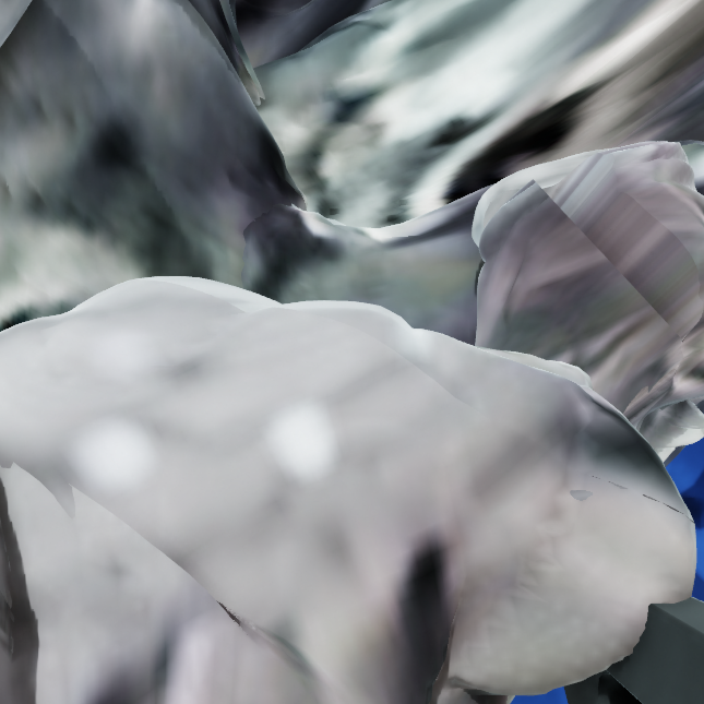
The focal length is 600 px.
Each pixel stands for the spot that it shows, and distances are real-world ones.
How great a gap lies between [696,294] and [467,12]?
0.466 ft

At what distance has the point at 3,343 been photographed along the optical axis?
70 millimetres

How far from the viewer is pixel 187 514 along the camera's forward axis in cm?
5.7

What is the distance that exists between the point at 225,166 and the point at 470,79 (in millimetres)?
91

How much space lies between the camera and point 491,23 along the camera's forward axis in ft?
0.675

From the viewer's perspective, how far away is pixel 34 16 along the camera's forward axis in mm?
140

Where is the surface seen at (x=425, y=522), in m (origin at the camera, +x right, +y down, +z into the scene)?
(0.008, 0.018, 0.062)

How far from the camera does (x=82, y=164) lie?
0.153 m

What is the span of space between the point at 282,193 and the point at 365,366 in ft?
0.471

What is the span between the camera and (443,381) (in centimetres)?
6.9

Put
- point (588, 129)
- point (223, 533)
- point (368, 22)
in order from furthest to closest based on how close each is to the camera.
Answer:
point (368, 22)
point (588, 129)
point (223, 533)

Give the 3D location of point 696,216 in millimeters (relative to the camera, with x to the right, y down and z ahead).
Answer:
(77, -30, 133)

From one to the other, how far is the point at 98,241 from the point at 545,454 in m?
0.135

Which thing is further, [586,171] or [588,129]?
[588,129]

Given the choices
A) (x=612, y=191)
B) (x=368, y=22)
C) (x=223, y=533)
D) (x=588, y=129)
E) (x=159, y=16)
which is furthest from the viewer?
(x=368, y=22)

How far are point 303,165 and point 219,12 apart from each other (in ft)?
0.184

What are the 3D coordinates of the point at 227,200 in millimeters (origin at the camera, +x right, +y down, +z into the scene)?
(-37, -45, 182)

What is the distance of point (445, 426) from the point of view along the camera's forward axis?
65mm

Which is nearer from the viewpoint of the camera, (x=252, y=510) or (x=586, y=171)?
(x=252, y=510)

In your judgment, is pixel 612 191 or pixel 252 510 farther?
pixel 612 191

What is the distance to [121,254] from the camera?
0.161m

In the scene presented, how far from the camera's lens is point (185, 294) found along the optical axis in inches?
3.08

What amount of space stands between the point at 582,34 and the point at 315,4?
0.115 metres
